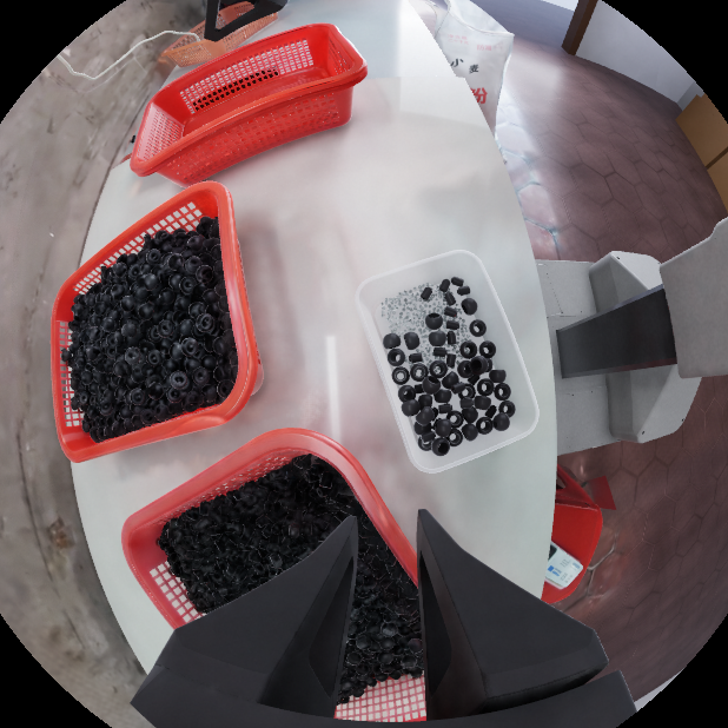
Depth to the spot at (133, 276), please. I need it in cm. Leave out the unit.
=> 26
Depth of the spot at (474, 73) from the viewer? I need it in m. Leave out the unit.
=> 0.54
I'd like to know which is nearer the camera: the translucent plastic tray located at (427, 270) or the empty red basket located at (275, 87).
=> translucent plastic tray
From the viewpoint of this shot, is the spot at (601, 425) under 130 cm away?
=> yes
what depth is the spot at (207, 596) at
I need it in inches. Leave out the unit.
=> 9
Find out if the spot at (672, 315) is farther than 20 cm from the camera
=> yes
